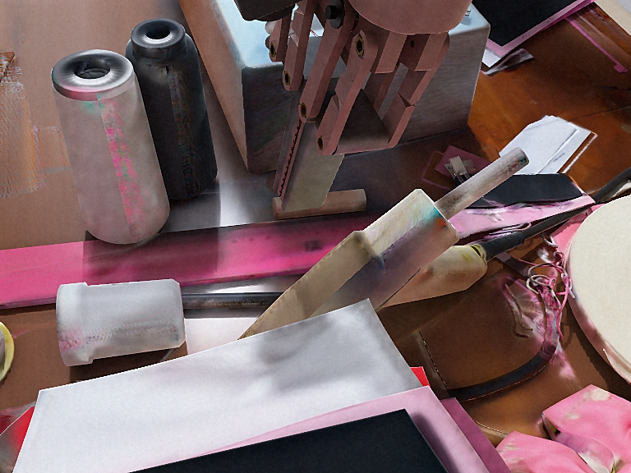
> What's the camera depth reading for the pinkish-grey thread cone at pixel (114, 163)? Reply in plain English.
The pinkish-grey thread cone at pixel (114, 163) sits about 0.353 metres away.
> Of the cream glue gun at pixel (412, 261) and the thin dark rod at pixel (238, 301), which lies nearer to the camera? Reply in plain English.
It looks like the cream glue gun is nearer.
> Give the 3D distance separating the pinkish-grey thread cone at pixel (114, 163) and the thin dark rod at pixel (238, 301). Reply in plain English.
~0.101 metres
